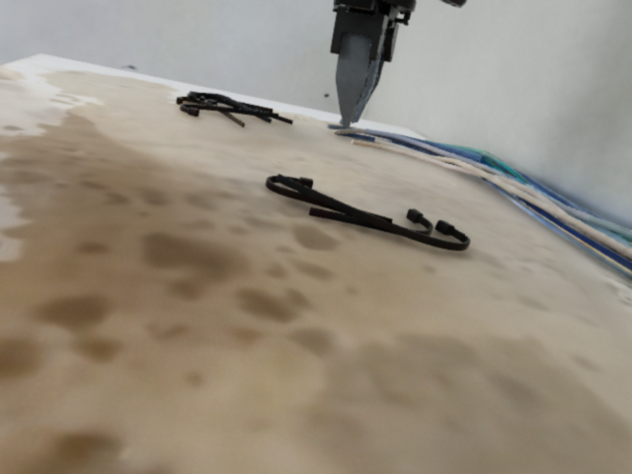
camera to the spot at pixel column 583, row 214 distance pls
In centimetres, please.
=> It's about 43.9 cm away.
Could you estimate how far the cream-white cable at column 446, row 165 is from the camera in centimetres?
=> 57.7 cm.
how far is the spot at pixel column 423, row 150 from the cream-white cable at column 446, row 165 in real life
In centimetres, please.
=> Around 6.3 cm.
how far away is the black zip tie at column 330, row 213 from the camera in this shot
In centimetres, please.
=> Estimated at 30.7 cm.
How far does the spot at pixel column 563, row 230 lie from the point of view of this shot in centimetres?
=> Approximately 40.5 cm.
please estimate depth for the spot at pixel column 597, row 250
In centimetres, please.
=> About 37.3 cm from the camera.
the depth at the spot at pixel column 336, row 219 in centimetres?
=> It's about 30.8 cm away.
